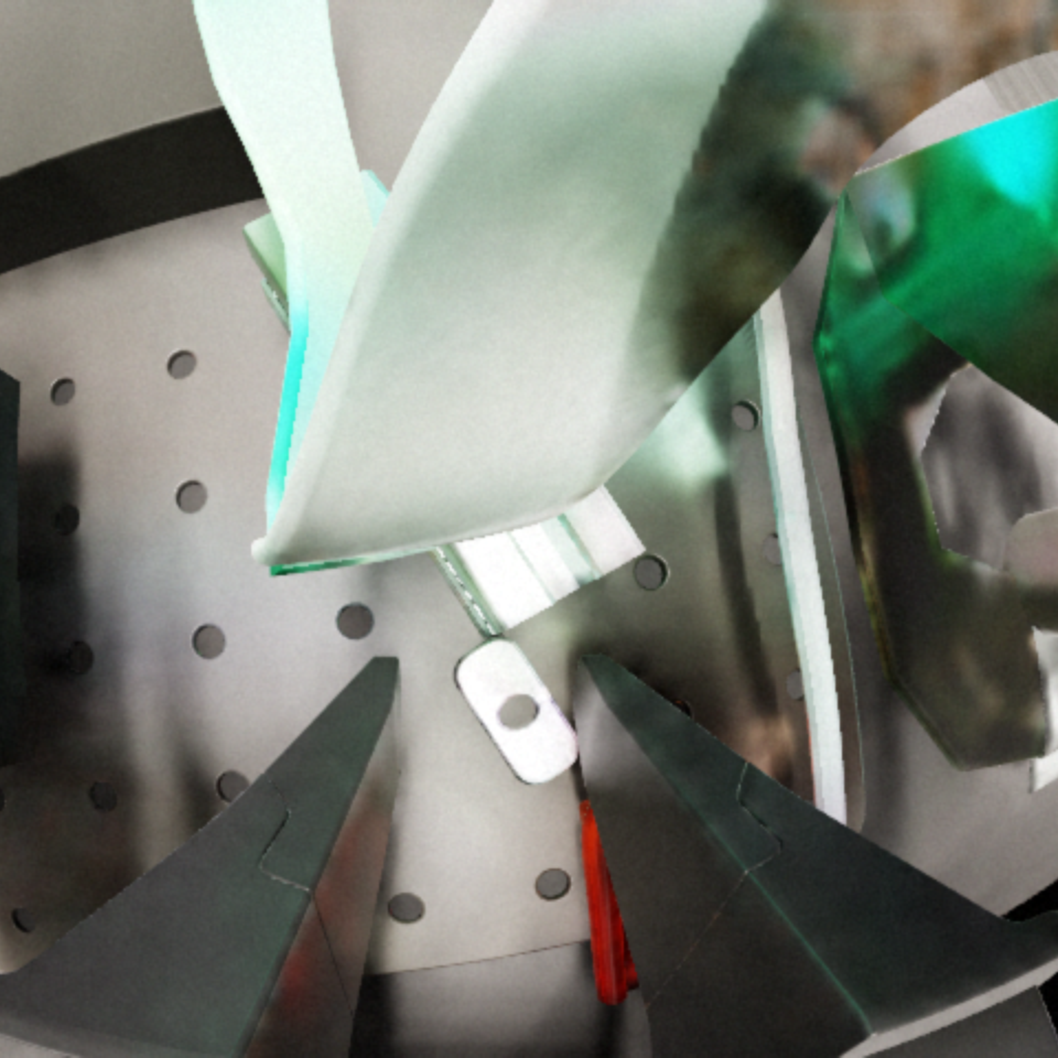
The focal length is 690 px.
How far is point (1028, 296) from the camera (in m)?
0.085
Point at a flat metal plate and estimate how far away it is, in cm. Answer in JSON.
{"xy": [525, 748], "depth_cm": 10.4}
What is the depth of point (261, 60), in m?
0.070
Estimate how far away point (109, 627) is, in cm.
11.1
